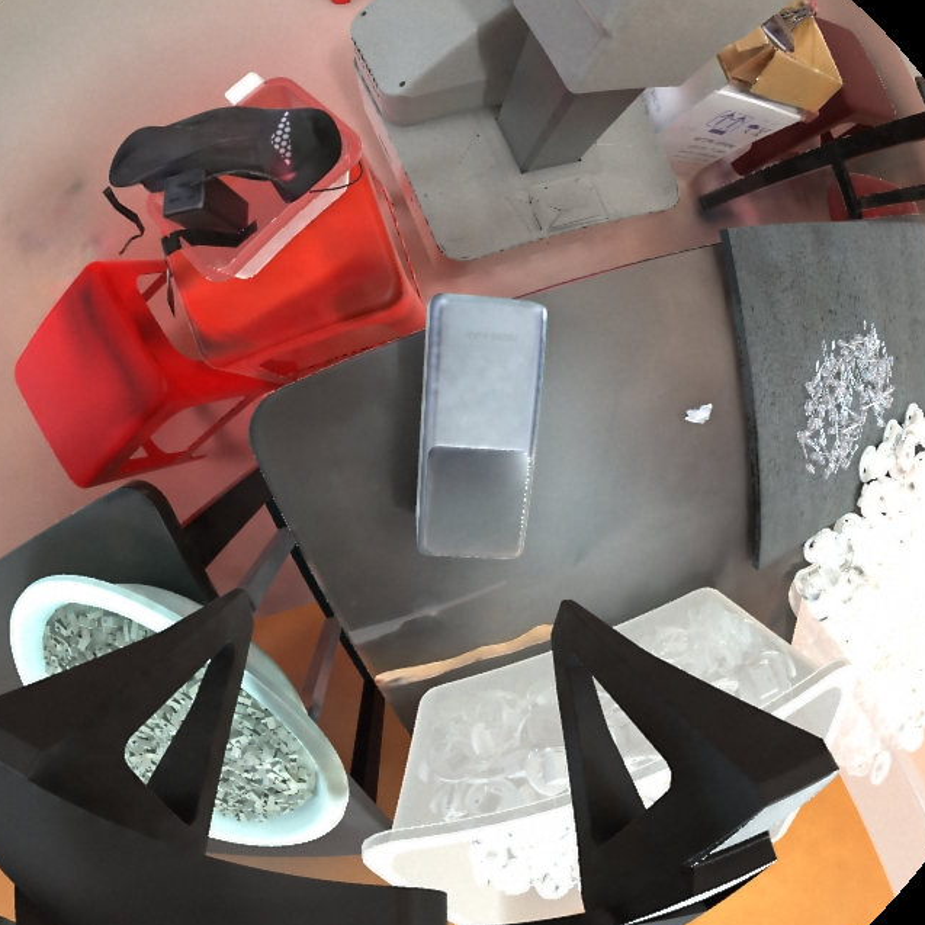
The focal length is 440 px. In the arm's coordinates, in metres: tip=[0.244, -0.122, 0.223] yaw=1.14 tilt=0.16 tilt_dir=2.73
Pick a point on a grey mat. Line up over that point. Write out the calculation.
Grey mat: at (787, 263)
Where the gripper would land: (411, 463)
Error right in the picture ≈ 0.249 m
Error up in the picture ≈ 0.164 m
Picture right, in the arm's axes = (cos(yaw), sin(yaw)) = (cos(1.14), sin(1.14)) = (0.418, 0.909)
Picture up, in the arm's axes = (-sin(yaw), cos(yaw)) = (-0.909, 0.418)
Move = error right * picture right + error up * picture up = 0.249 * (0.418, 0.909) + 0.164 * (-0.909, 0.418) = (-0.045, 0.295) m
Target = tip + move = (0.244, -0.122) + (-0.045, 0.295) = (0.199, 0.173) m
Length of the move = sqrt((-0.045)^2 + 0.295^2) = 0.298 m
Lined up to begin with (within 0.02 m)? 0.298 >= 0.02, so no
